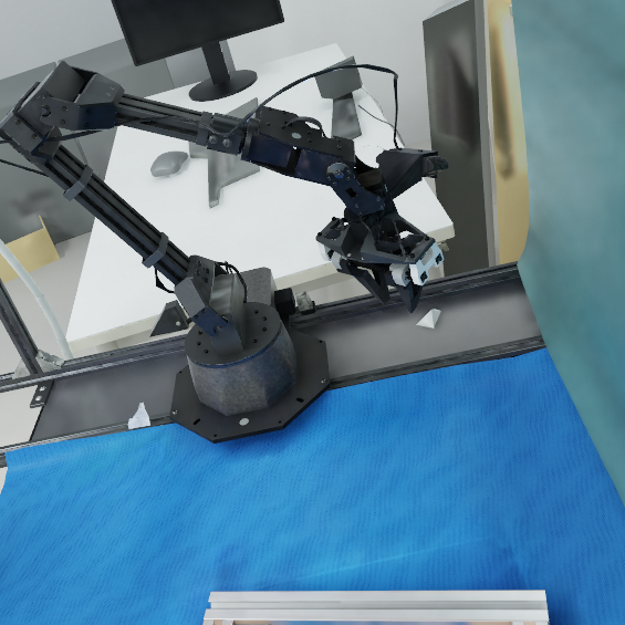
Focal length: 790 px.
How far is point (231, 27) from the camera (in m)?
2.097
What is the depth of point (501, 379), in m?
0.917
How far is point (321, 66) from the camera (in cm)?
213.0
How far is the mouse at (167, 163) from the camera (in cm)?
180.6
